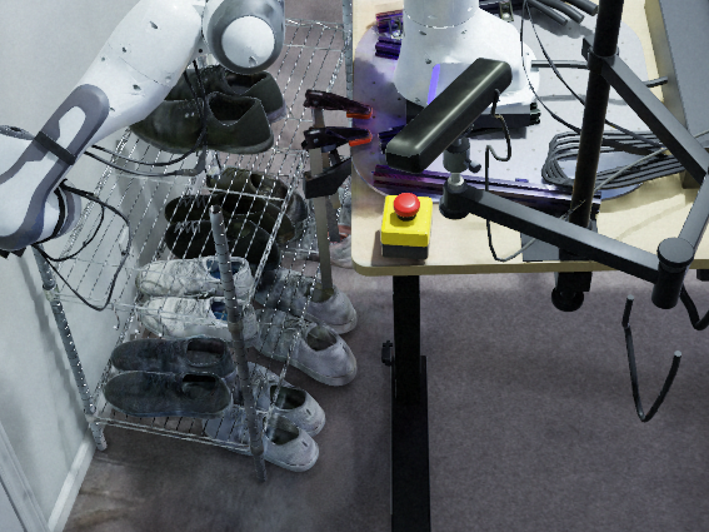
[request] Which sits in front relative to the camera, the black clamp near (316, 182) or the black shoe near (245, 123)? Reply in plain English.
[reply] The closer one is the black clamp.
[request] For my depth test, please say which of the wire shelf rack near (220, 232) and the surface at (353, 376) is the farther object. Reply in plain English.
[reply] The farther one is the surface at (353, 376).
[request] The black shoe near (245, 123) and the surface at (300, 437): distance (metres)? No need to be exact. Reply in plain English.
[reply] roughly 0.7 meters
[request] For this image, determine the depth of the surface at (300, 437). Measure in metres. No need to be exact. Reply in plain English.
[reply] It's about 2.7 meters away.
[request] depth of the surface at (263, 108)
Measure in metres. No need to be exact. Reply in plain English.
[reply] About 2.6 meters from the camera.
